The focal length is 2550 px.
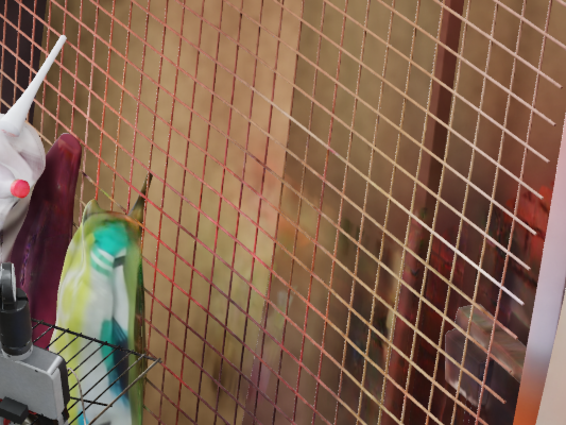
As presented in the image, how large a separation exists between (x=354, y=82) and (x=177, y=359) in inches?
35.93

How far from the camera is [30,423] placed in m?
4.218

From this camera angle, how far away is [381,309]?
4859 mm

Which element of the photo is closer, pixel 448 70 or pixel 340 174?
pixel 448 70

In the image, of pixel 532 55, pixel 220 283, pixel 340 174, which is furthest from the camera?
pixel 220 283

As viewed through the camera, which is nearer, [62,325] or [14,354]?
[14,354]

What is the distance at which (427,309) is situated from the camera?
4719 mm

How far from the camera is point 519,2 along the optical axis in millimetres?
4271

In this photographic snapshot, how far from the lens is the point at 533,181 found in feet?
14.147

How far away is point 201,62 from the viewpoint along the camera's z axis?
5181 millimetres

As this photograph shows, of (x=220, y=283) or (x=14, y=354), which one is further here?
(x=220, y=283)

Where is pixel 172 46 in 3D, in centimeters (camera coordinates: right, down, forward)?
(-22.7, -34.2, 524.6)

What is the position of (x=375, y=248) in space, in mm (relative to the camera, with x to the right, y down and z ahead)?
(176, 68, 4844)

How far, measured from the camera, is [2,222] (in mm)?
4449

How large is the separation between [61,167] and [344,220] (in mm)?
659

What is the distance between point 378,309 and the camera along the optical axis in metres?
4.868

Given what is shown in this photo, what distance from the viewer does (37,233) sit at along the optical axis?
4.600 m

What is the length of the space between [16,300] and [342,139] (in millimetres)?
1265

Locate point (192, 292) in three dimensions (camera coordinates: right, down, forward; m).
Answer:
(-0.189, 0.168, 5.345)

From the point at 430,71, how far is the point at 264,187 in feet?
2.159

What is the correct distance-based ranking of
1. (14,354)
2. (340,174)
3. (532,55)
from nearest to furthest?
(14,354) < (532,55) < (340,174)

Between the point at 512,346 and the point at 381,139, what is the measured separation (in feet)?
2.016

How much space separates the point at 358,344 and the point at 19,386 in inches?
47.70
